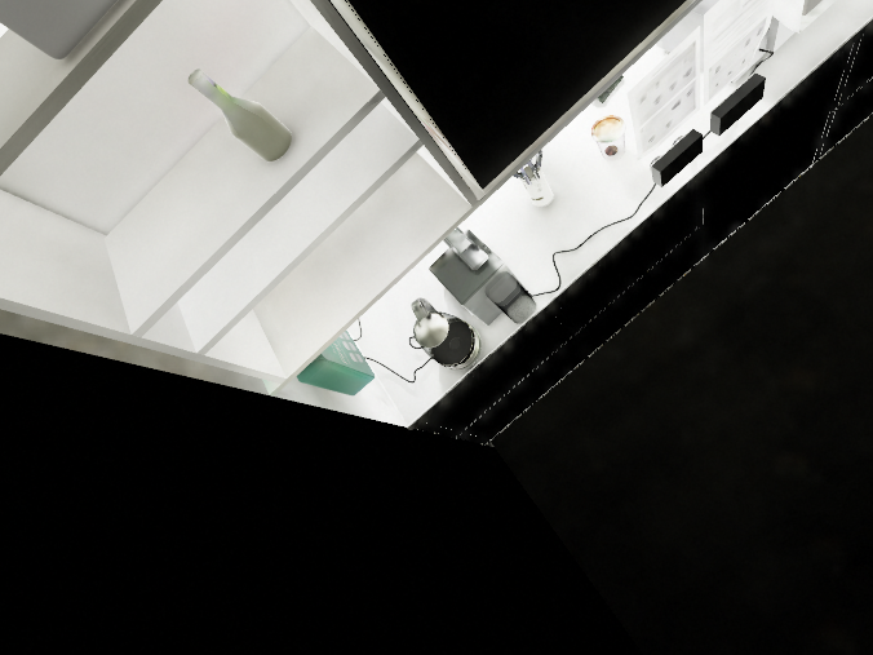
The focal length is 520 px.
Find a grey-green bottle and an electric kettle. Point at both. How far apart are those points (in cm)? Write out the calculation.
Grey-green bottle: at (242, 114), depth ≈ 75.2 cm
Electric kettle: at (441, 339), depth ≈ 150.9 cm
Difference across the image ≈ 55.5 cm
Depth difference = 150.9 - 75.2 = 75.7 cm
Straight-line distance = √(difference across the image² + depth difference²) = √(55.5² + 75.7²) = 93.9 cm
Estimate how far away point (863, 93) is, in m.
1.884
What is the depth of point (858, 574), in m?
1.735
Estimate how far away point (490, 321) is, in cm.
167.9
